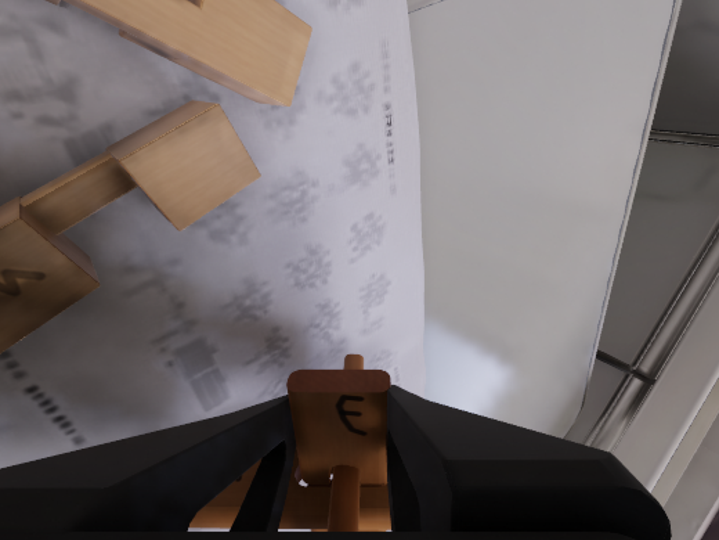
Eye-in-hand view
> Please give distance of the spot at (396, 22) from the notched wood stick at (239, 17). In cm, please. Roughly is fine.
Roughly 7 centimetres.
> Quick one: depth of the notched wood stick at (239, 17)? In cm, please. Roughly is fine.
Roughly 8 centimetres.
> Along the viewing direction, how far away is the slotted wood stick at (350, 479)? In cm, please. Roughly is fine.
Roughly 11 centimetres.
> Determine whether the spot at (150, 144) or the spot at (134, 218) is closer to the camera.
The spot at (150, 144).
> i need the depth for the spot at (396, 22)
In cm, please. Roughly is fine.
Roughly 13 centimetres.
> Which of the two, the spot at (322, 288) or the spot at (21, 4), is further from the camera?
The spot at (322, 288).
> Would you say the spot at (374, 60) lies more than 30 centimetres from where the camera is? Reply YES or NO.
NO.
